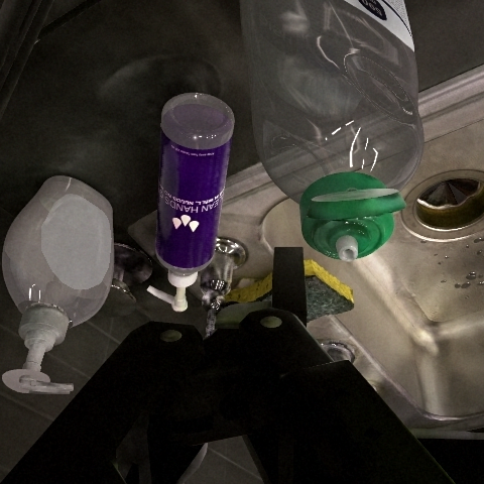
check: width of the clear soap dispenser @ (72, 241) < 14 centimeters? Write 1 for yes and 0 for no. Answer: 1
What's the grasp width for the purple bottle @ (206, 149), in centimeters? Answer: 5 centimeters
The clear dish soap bottle @ (334, 126) to the purple bottle @ (206, 149), how far, in centimeters? Answer: 21 centimeters
